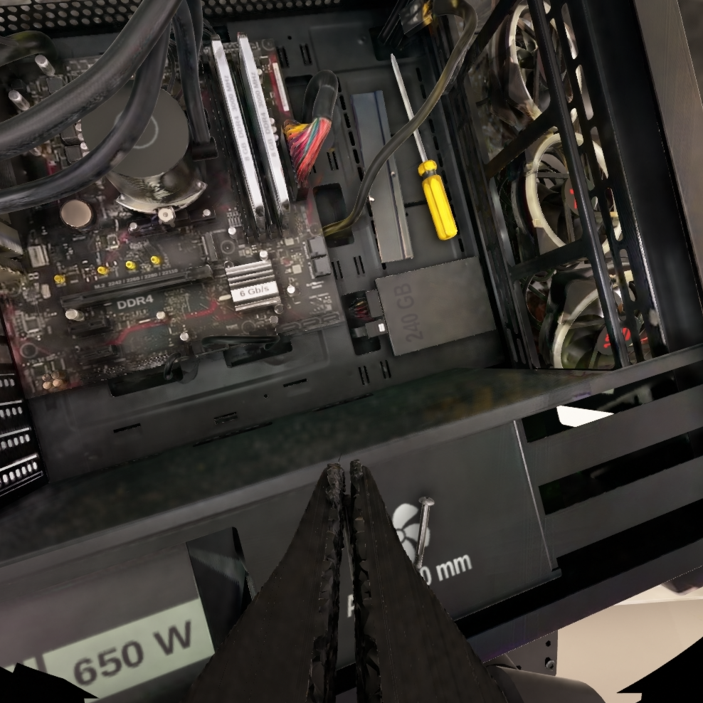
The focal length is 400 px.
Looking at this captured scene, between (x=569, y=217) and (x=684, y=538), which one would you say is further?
(x=569, y=217)

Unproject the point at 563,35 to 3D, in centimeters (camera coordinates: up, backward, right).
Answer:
(18.3, -23.2, 12.3)

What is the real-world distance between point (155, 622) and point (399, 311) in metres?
0.264

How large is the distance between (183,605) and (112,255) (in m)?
0.254

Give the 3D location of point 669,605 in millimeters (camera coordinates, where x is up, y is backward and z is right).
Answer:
(-876, -1389, 1098)

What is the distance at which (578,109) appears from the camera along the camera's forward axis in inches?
9.25

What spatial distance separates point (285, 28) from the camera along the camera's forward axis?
0.341 metres

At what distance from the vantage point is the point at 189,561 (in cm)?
16.7

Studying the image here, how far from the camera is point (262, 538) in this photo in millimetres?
159

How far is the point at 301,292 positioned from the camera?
0.331 m

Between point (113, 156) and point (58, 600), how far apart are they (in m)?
0.203

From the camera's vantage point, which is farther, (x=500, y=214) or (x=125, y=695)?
(x=500, y=214)

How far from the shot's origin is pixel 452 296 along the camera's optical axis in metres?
0.356

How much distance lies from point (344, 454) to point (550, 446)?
0.320 ft

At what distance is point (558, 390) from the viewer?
0.187 metres

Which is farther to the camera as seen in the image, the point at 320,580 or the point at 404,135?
the point at 404,135

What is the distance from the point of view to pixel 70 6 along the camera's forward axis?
29.3cm

